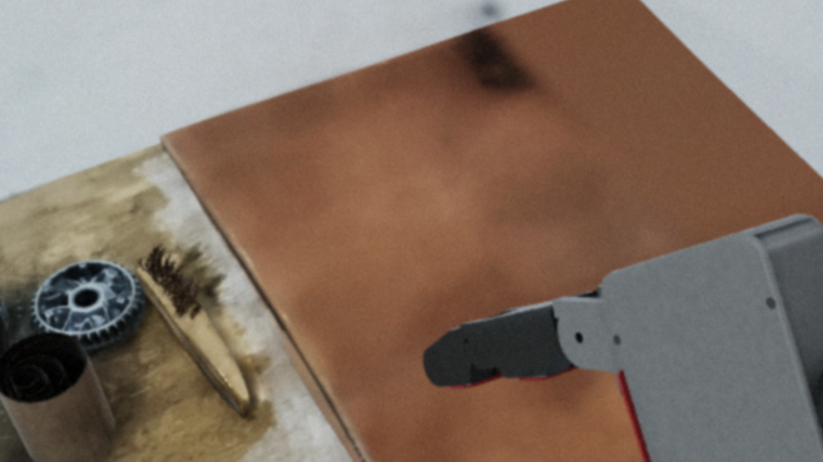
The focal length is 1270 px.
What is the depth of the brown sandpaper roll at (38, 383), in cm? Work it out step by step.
Actual span: about 7.6 cm
Endpoints: (3, 401), (88, 358)
Span in pixels = sqrt((88 - 3)^2 + (401 - 358)^2) = 95 px
Depth = focal length * actual span / span in pixels = 1270 * 7.6 / 95 = 101.6 cm
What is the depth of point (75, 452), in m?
1.09
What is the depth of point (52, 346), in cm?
109.0
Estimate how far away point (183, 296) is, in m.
1.18
